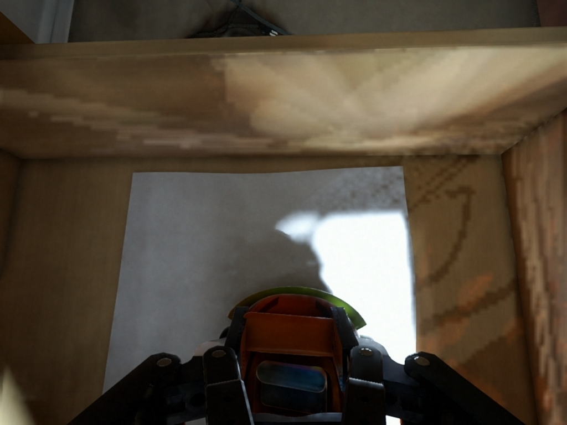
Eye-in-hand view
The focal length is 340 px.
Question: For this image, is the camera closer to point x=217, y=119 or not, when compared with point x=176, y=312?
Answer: yes

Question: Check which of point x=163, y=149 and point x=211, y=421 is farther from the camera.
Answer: point x=163, y=149

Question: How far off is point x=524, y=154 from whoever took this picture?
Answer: 9.1 in

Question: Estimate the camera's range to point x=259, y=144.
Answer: 9.8 in

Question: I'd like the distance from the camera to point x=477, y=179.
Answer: 10.1 in

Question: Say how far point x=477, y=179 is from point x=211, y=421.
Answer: 9.8 in

